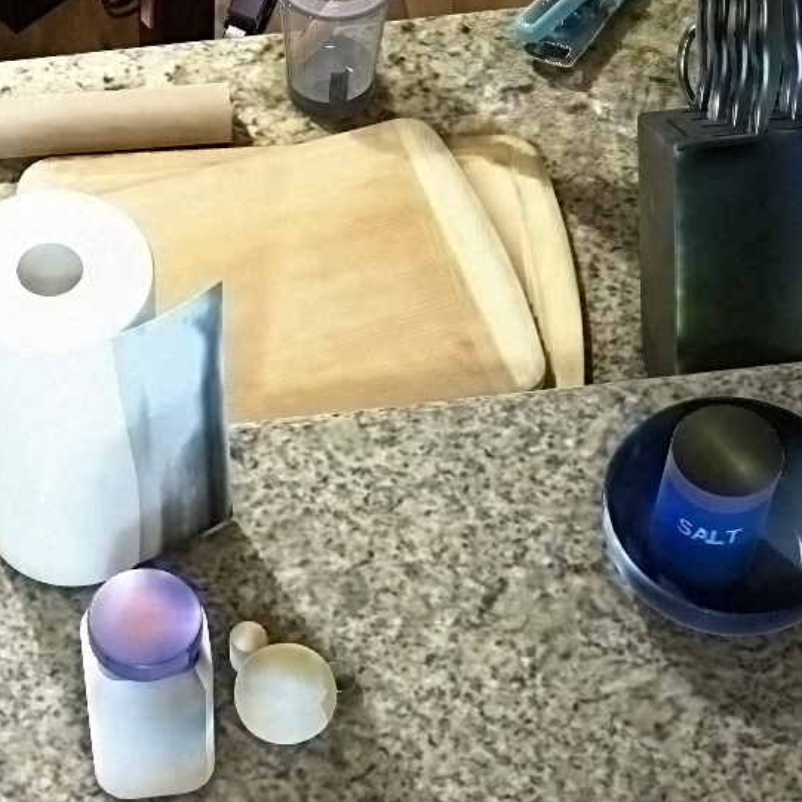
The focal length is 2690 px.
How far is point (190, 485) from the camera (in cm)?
183.2
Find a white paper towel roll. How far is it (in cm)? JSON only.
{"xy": [128, 479], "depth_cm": 178.0}
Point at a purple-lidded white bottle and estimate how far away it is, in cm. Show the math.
Position in the image: (163, 623)
Edges: (86, 688), (213, 675)
Size in pixels = sqrt((213 - 86)**2 + (688 - 675)**2) = 128 px
True size ~ 8.0 cm
Distance from the camera = focal length * true size / size in pixels = 2690 * 8.0 / 128 = 168.1 cm
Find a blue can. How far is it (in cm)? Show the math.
Position in the image: (709, 510)
Edges: (659, 484), (767, 511)
Size in pixels = sqrt((767 - 659)**2 + (511 - 484)**2) = 111 px
True size ~ 7.2 cm
Distance from the camera = focal length * true size / size in pixels = 2690 * 7.2 / 111 = 174.5 cm
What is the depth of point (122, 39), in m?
3.426
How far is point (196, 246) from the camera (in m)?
2.132
